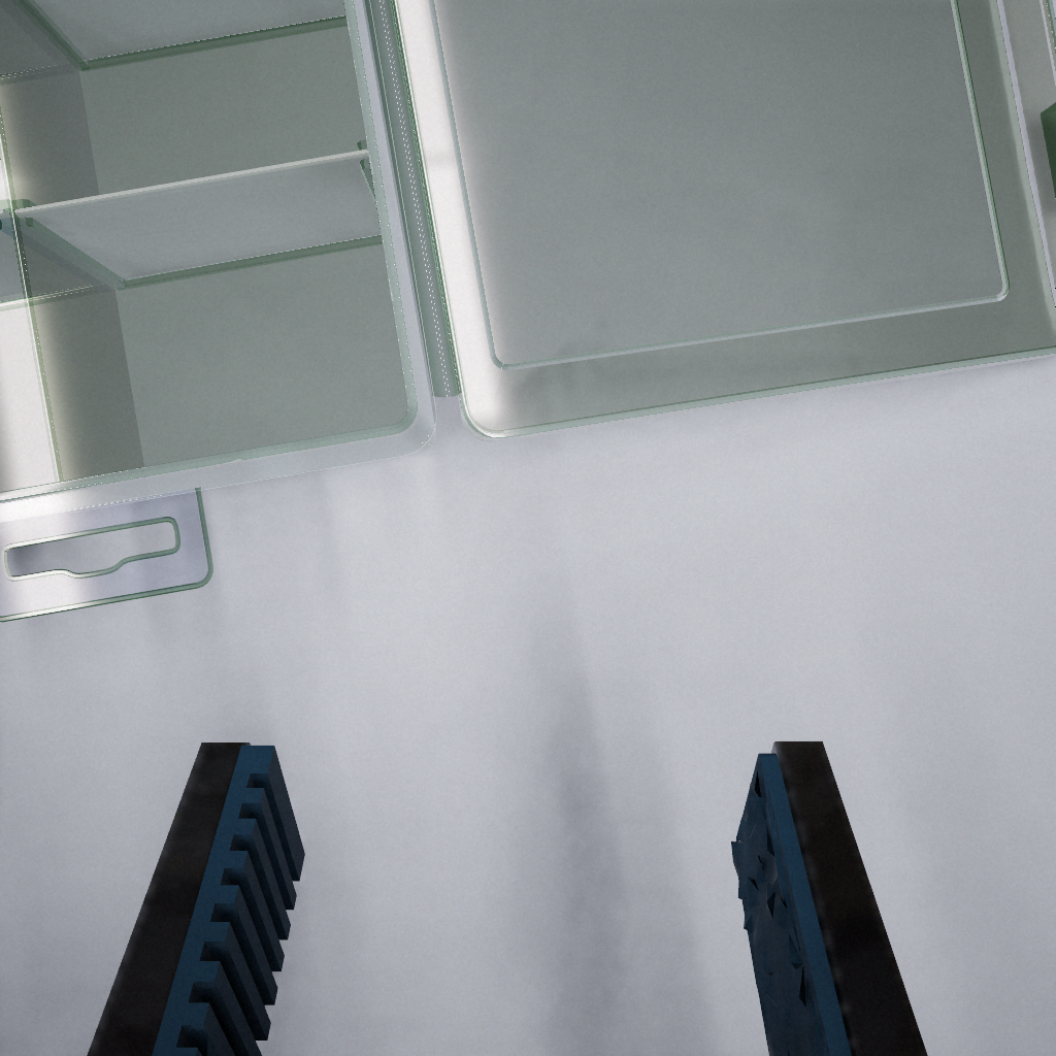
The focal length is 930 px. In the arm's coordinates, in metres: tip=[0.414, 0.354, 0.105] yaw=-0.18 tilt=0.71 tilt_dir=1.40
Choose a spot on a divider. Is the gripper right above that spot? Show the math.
Divider: pixel (287, 217)
Where the gripper would land: (522, 698)
Gap right in the picture ≈ -0.046 m
Gap up in the picture ≈ 0.097 m
Picture right, in the arm's axes = (cos(yaw), sin(yaw)) = (cos(-0.18), sin(-0.18)) = (0.984, -0.179)
Picture up, in the arm's axes = (-sin(yaw), cos(yaw)) = (0.179, 0.984)
Move = gap right * picture right + gap up * picture up = -0.046 * (0.984, -0.179) + 0.097 * (0.179, 0.984) = (-0.028, 0.104) m
Goal = tip + move = (0.414, 0.354) + (-0.028, 0.104) = (0.386, 0.458) m
Length of the move = sqrt((-0.028)^2 + 0.104^2) = 0.108 m
Lined up (within 0.02 m)? 0.108 >= 0.02, so no
